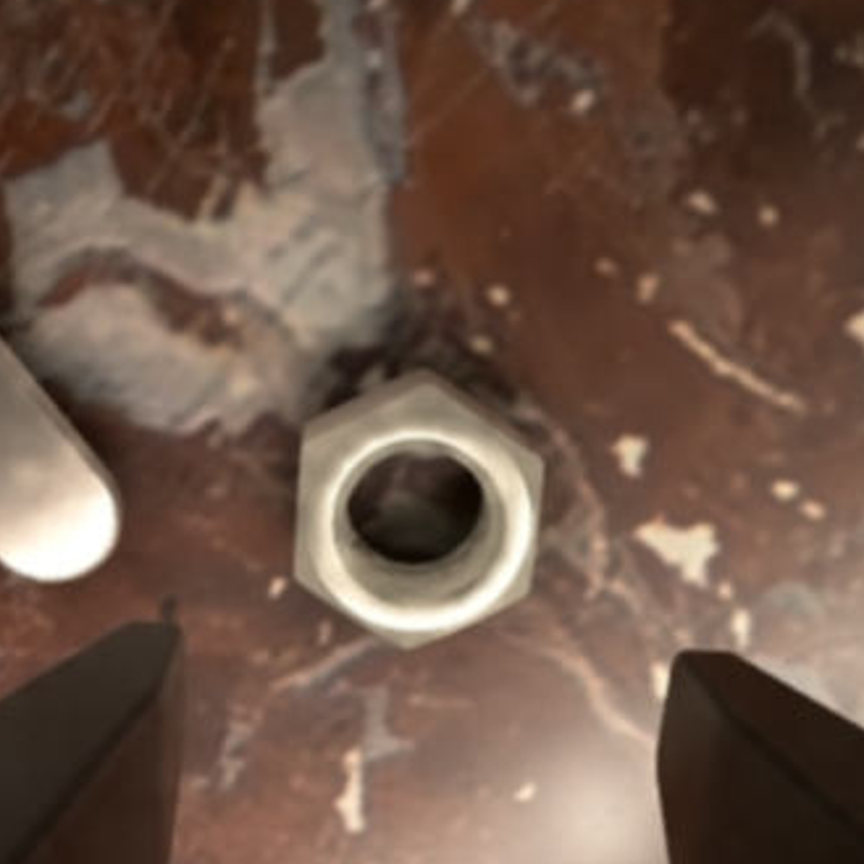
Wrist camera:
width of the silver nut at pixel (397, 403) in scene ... 2.3 cm.
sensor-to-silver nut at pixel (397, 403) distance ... 14.3 cm.
